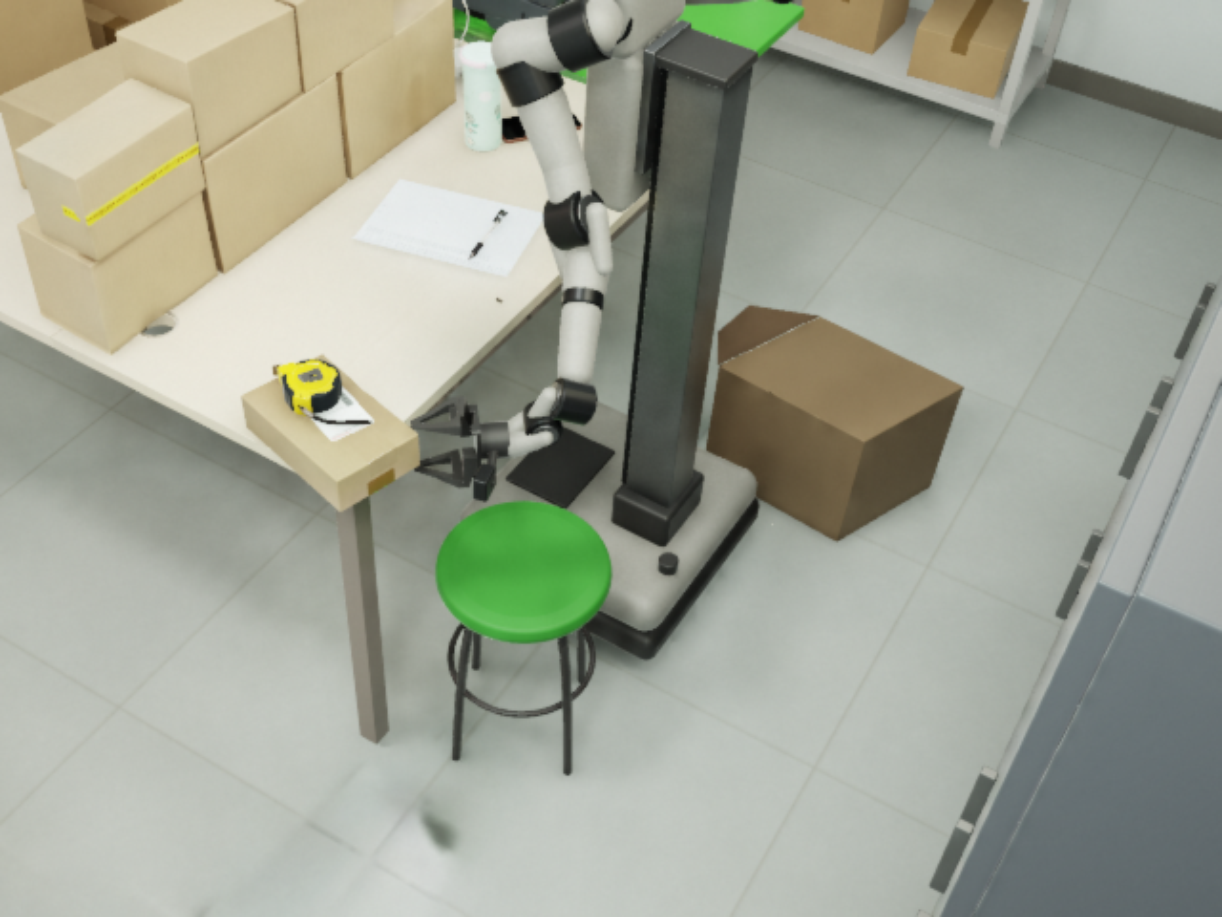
- Distance (the brown shipping box at [365, 469], the carton at [862, 419]): 1.2 m
- max dimension of the box at [115, 188]: 0.3 m
- the stool at [533, 574] range from camera: 2.4 m
- the brown shipping box at [365, 469] or the carton at [862, 419] farther away: the carton
- width across the box at [115, 188]: 0.2 m
- the mint green water bottle at [482, 69] camera depth: 2.7 m
